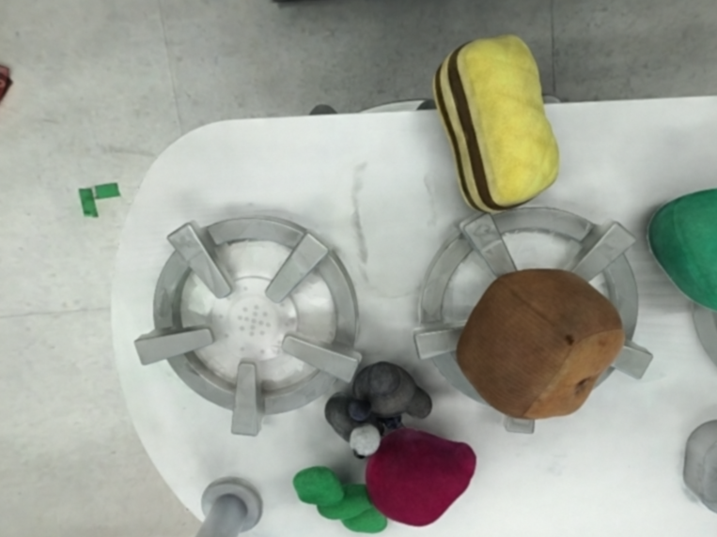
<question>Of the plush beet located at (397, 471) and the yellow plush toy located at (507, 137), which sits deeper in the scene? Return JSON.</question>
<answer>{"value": "plush beet"}</answer>
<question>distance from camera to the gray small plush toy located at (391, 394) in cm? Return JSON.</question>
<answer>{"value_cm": 25.4}</answer>
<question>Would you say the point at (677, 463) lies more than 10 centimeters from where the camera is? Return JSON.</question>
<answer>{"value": true}</answer>
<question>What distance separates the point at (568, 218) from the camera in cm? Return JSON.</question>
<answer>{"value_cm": 24.1}</answer>
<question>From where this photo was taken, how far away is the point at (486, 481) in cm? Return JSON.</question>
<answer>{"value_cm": 29.6}</answer>
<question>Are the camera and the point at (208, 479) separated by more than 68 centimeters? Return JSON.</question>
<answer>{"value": false}</answer>
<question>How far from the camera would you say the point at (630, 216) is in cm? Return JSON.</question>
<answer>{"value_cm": 24.9}</answer>
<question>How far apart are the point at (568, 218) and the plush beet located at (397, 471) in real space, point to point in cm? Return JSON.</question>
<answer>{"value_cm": 17.8}</answer>
